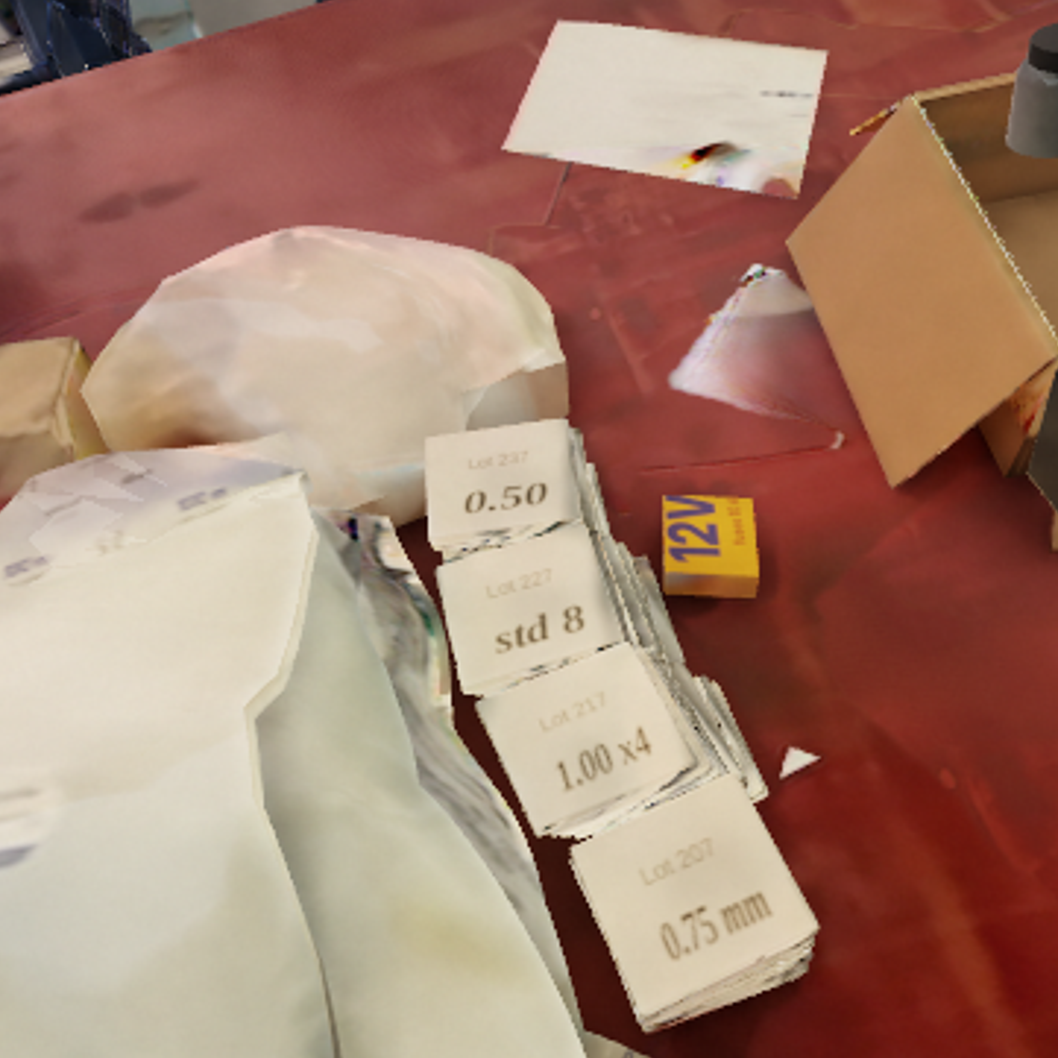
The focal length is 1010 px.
viewer distance to the white packet located at (505, 493):
595 mm.
further back: the white paper sheet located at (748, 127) or the mailer bag located at (63, 992):
The white paper sheet.
the small yellow box located at (719, 555) width:
59 mm.
